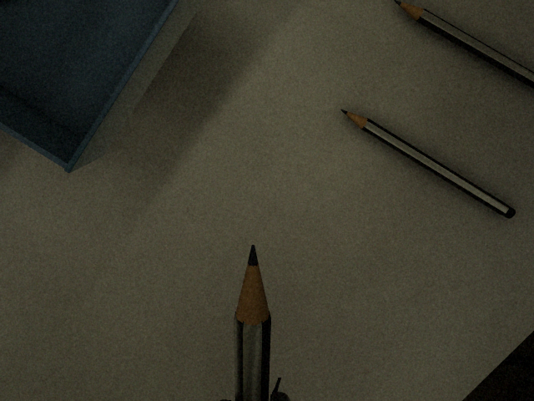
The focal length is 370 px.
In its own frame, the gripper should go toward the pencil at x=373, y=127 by 2.9 inches to the right and 1.6 inches up.
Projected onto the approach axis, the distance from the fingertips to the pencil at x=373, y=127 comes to 5.8 inches.
